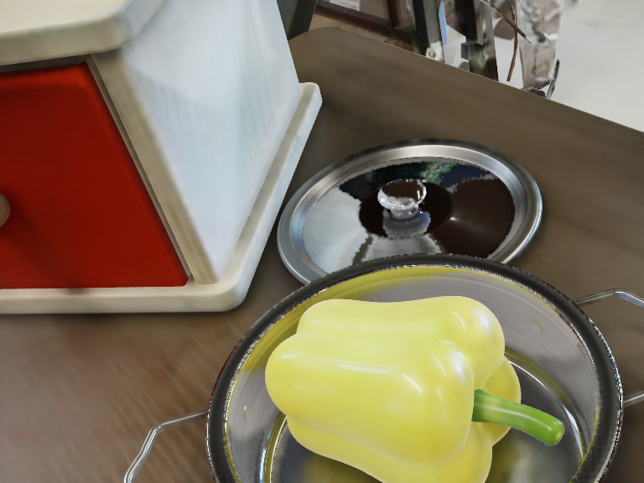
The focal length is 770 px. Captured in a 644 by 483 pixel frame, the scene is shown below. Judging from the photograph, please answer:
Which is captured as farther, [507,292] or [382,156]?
[382,156]

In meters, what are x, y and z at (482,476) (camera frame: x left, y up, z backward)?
(-0.038, -0.055, -0.179)

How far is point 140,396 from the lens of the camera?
0.808 ft

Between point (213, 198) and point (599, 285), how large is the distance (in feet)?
0.428

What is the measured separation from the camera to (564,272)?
24.9 centimetres

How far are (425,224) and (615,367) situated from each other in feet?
0.359

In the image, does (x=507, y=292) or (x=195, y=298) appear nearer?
(x=507, y=292)

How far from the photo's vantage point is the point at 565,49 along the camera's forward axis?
1.809 meters

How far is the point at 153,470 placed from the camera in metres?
0.222

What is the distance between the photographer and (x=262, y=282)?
27.8cm

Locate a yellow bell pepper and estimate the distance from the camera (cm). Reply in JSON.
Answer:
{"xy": [413, 360], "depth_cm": 17.0}

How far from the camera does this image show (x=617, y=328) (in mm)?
226

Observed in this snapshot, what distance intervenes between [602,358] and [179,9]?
0.545 ft

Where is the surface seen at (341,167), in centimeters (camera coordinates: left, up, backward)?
(-0.8, 3.1, -31.8)

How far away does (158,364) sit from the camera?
0.840 feet

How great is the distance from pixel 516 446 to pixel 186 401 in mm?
101

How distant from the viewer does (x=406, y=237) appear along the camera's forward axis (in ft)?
0.894

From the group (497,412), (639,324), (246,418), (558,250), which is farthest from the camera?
(558,250)
